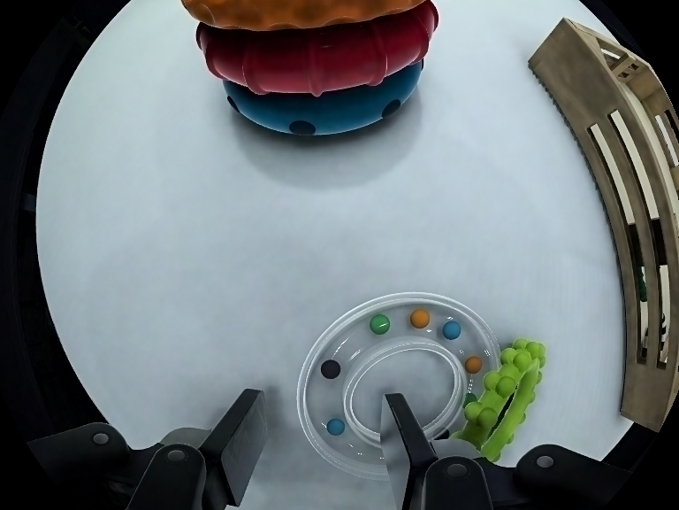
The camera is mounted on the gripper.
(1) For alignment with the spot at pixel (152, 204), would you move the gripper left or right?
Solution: left
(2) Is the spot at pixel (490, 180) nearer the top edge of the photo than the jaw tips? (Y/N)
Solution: Y
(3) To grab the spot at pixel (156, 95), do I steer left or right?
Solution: left
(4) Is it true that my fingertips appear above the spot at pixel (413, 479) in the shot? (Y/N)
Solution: Y
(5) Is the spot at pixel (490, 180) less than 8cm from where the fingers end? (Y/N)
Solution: N
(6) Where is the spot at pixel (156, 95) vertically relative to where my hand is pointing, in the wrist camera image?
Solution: up 16.5cm
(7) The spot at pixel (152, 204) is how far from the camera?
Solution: about 10.3cm
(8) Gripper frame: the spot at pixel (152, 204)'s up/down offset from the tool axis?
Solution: up 8.7cm
